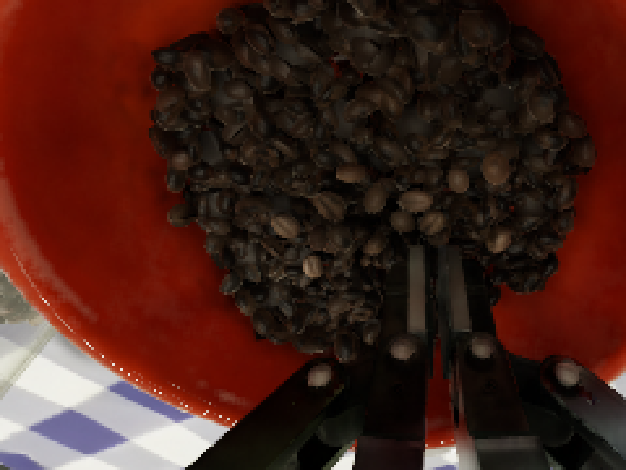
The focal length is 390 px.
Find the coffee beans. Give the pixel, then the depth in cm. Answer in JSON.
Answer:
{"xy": [256, 207], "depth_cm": 12.8}

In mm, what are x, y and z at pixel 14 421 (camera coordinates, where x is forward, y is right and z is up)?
(302, -164, -111)

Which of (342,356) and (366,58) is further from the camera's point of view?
(342,356)

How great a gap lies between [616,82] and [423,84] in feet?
0.152

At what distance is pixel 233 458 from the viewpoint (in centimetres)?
8.1

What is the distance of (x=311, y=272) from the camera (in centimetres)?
13.7

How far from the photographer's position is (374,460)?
0.068 metres

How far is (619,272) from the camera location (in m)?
0.087

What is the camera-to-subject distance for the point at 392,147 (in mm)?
108

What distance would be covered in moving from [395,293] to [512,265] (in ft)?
0.141

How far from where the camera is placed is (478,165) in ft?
0.342

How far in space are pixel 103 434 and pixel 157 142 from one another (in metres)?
0.244

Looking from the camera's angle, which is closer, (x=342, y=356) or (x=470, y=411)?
(x=470, y=411)

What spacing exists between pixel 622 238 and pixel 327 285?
0.096 m

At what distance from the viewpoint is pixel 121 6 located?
0.282 ft

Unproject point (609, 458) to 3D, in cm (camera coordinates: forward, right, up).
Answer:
(6.3, 5.8, -4.3)

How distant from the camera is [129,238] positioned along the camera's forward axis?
13.3cm

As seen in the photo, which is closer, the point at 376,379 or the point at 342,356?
the point at 376,379
